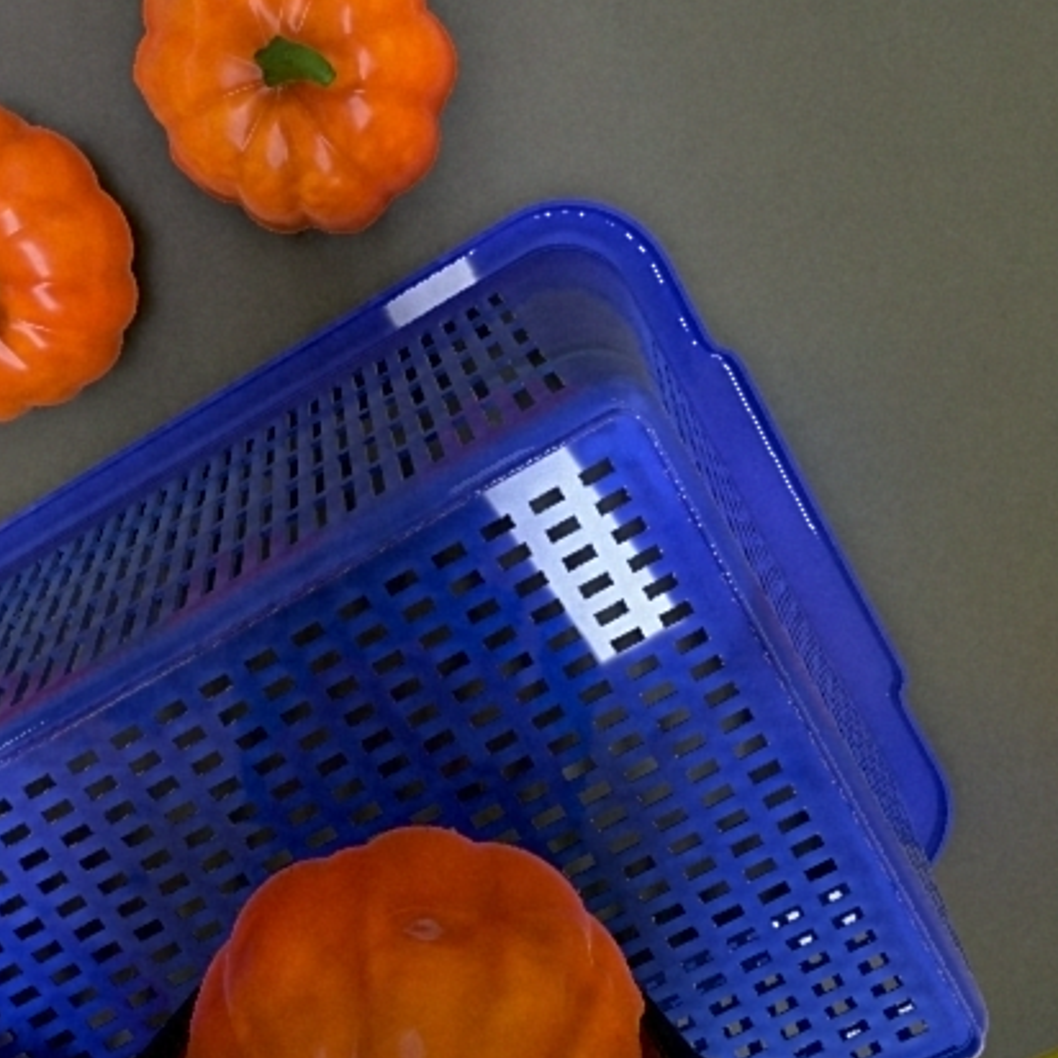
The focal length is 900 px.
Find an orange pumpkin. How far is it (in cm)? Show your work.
Location: (345, 1023)
Edge pixels: (187, 1055), (641, 1055)
Size in the image = 641 - 187 = 454 px
True size: about 7.6 cm
Depth = focal length * true size / size in the image = 900 * 7.6 / 454 = 15.1 cm
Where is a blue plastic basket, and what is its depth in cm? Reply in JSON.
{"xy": [602, 327], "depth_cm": 21.5}
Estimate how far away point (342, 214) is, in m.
0.238
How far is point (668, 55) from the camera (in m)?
0.258
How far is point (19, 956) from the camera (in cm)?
21.0
